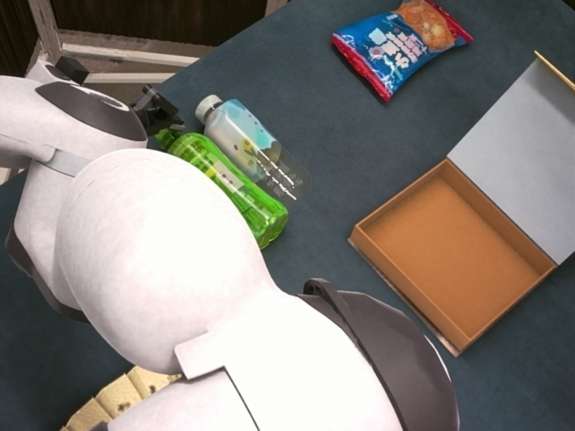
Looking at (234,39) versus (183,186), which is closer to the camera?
(183,186)

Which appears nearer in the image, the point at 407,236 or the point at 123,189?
the point at 123,189

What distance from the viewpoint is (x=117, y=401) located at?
83.5 centimetres

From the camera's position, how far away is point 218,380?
367mm

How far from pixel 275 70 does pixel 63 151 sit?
0.497 meters

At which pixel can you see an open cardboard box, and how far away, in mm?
(484,266), 974 mm

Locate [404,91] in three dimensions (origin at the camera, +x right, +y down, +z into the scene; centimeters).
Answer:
(17.1, -18.2, 109.2)

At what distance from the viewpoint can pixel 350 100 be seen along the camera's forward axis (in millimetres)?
1075

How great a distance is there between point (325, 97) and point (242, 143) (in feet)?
0.595

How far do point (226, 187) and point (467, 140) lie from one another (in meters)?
0.325

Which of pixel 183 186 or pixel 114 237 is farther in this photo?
pixel 183 186

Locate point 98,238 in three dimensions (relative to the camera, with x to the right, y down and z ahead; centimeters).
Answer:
(-9.9, 1.2, 39.1)

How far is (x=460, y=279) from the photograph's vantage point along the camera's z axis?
0.962m

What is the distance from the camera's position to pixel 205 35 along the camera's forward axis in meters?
1.696

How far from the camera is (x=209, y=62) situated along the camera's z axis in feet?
3.549

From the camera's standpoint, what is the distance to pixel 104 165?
1.500ft

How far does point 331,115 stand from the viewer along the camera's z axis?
3.481 ft

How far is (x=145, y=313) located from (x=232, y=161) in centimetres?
61.7
